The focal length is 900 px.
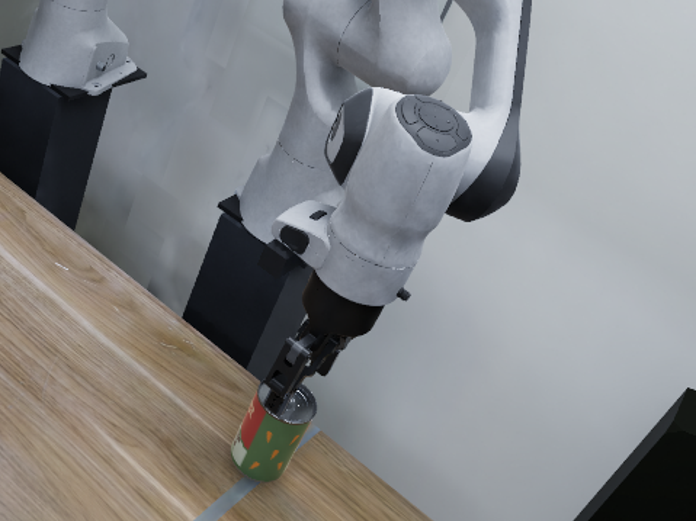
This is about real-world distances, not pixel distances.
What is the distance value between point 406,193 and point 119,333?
477mm

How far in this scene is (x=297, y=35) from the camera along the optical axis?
1.223 m

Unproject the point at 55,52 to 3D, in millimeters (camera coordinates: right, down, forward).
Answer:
(-484, -346, 1433)

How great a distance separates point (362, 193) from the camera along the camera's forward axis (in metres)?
0.778

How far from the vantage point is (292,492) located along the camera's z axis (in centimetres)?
99.8

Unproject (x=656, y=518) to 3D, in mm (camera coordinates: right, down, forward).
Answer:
(548, 466, 1770)

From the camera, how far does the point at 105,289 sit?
112.7 cm

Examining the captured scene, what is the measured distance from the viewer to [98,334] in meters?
1.061

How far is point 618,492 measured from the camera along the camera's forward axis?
5.865ft

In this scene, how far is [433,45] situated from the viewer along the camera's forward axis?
1.150 metres

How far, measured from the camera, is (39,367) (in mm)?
984

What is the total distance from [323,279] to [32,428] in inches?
14.06

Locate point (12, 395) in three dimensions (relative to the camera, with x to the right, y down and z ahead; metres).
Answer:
(-0.361, 0.147, 0.940)

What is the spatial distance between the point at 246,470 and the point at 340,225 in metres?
0.327

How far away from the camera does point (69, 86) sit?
1.466m
